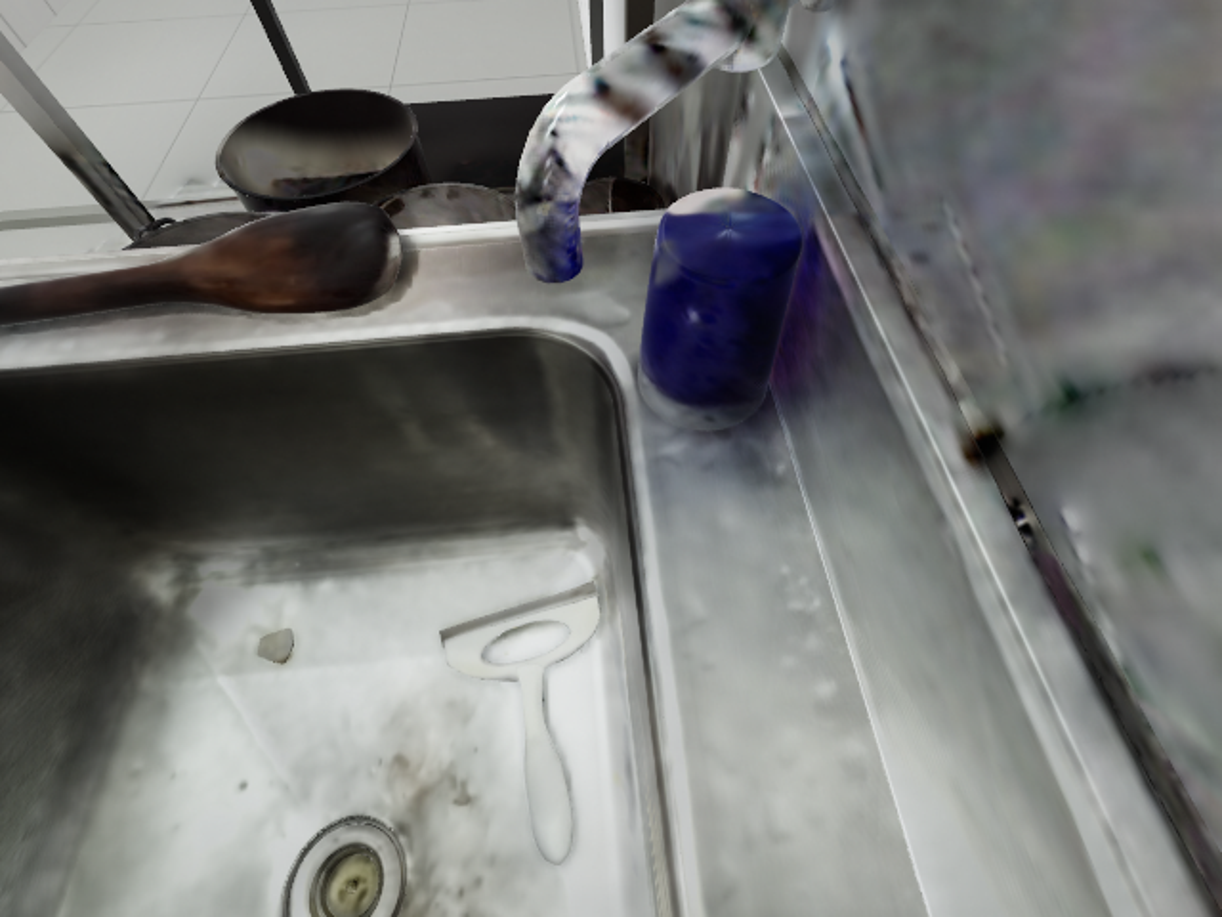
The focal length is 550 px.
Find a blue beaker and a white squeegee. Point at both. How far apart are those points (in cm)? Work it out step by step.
Blue beaker: at (732, 243), depth ≈ 24.1 cm
White squeegee: at (558, 843), depth ≈ 46.4 cm
Gap in the image plane ≈ 42.8 cm
Depth gap = 46.4 - 24.1 = 22.3 cm
Straight-line distance = √(gap in the image plane² + depth gap²) = √(42.8² + 22.3²) = 48.3 cm
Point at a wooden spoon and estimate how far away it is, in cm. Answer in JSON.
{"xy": [268, 276], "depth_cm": 35.9}
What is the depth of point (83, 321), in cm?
37.2
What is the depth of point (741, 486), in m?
0.299
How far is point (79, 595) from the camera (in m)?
0.525
